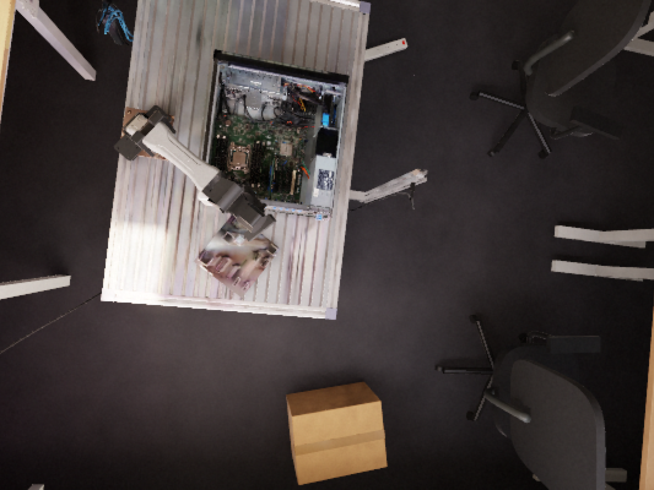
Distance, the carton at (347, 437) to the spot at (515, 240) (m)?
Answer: 1.58 m
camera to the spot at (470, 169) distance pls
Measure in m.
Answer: 2.45 m
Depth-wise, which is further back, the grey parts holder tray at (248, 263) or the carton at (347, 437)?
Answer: the carton
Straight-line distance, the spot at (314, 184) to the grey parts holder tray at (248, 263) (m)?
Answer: 0.38 m
